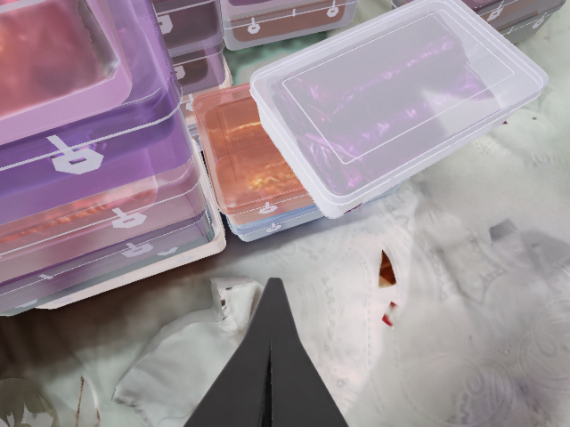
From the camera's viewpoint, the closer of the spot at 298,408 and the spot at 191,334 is the spot at 298,408.
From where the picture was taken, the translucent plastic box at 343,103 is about 19.3 centimeters away.
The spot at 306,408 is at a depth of 6.9 centimeters.
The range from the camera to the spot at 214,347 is 21.6 centimeters.
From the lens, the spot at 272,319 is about 9.6 centimeters away.
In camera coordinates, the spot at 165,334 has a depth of 22.8 centimeters.
